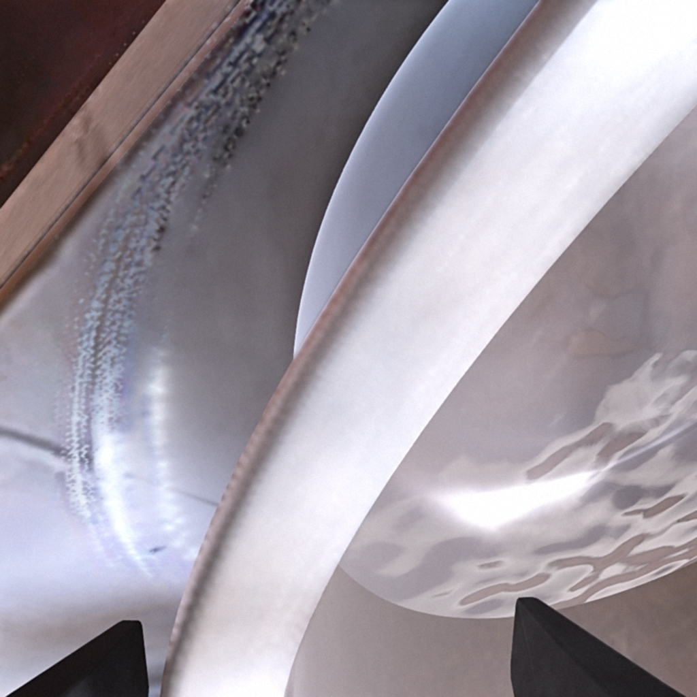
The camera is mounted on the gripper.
By my estimate, pixel [666, 583] is 25.1 cm from the camera.
For pixel [107, 695] versus pixel [659, 111], the deeper object is pixel [107, 695].
The distance from the camera to pixel [508, 625] is 22.6 cm.
Of pixel [130, 634] and pixel [518, 30], the lower depth value goes to pixel [518, 30].
The camera sees pixel [401, 95] at a depth of 10.5 cm.
